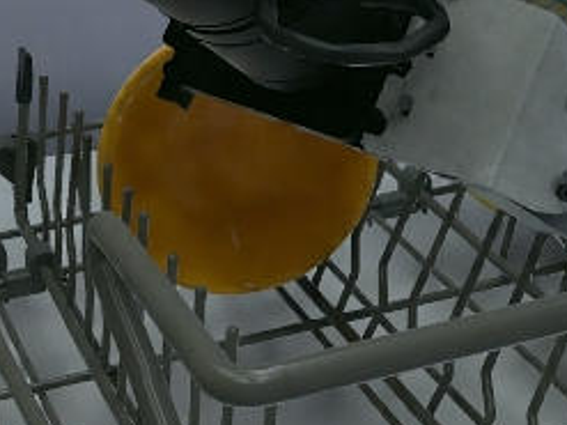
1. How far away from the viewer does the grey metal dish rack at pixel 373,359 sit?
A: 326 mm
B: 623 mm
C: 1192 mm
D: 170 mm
D
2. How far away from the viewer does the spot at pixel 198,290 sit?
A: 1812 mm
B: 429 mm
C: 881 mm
B
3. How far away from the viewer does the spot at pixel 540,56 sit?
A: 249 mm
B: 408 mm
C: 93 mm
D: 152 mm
B
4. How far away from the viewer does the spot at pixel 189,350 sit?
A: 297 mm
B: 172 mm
B
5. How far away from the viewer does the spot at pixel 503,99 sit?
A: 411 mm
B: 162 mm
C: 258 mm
A
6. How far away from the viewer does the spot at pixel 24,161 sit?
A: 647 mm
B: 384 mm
A
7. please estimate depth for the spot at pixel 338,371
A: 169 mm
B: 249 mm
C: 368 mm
A
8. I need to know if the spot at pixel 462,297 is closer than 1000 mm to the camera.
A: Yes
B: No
A
